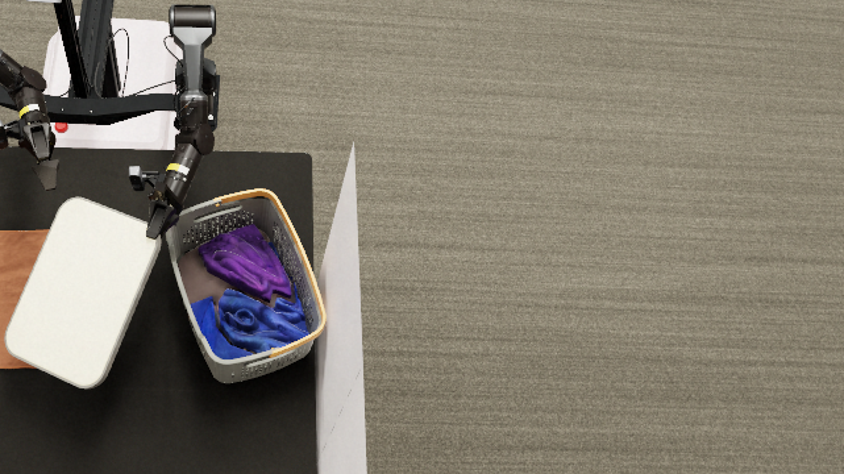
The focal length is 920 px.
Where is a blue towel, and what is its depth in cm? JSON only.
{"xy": [281, 329], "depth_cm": 200.8}
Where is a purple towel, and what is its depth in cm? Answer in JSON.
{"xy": [237, 252], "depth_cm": 207.4}
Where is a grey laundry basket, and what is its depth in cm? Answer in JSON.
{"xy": [265, 206], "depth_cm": 208.3}
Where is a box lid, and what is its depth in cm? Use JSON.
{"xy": [75, 333], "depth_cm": 181.9}
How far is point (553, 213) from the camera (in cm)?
320.2
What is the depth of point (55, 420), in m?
1.947
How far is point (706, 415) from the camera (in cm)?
291.5
